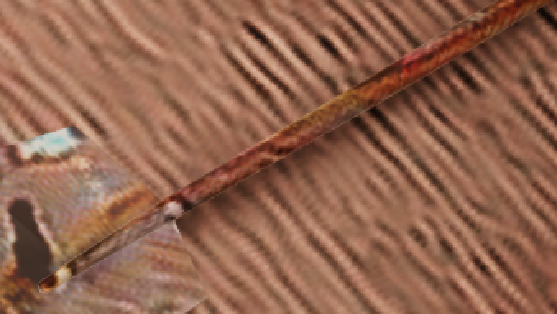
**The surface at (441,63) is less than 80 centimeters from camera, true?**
yes

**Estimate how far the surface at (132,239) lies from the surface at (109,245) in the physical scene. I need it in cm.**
approximately 0.4 centimeters

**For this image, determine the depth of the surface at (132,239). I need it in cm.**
approximately 34.3 centimeters

